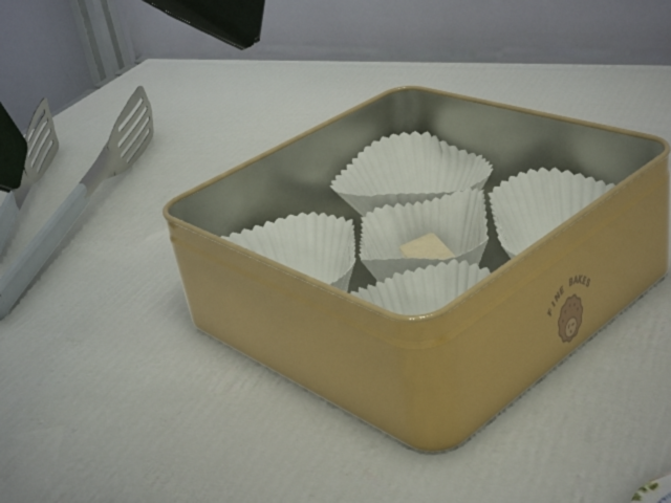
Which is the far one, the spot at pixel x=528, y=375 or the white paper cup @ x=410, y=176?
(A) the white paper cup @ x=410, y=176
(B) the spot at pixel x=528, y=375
(A)

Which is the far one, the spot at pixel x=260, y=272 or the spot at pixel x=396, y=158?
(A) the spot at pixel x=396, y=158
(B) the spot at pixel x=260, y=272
(A)

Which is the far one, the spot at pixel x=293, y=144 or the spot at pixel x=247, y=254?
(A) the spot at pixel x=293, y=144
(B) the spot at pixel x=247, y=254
(A)

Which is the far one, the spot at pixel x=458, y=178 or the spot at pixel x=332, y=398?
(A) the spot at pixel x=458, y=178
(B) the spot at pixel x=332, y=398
(A)

